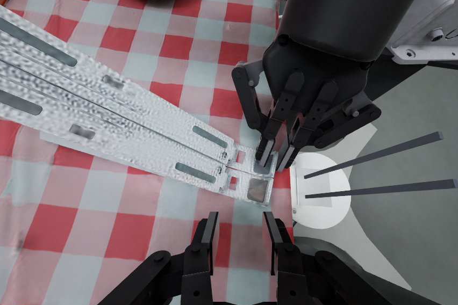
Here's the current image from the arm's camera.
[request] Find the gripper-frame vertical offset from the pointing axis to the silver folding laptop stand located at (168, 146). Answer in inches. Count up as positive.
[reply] 2
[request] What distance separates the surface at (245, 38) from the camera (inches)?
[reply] 11
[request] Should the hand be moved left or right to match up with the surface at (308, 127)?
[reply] right
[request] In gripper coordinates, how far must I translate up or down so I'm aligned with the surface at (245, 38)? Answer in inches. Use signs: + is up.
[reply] 7
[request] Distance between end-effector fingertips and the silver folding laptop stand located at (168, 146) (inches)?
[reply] 4
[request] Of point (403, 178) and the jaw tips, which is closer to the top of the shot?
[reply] point (403, 178)
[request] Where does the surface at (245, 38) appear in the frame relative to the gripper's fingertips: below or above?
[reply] above
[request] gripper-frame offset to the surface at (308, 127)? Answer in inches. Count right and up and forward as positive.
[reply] [2, 3, 1]
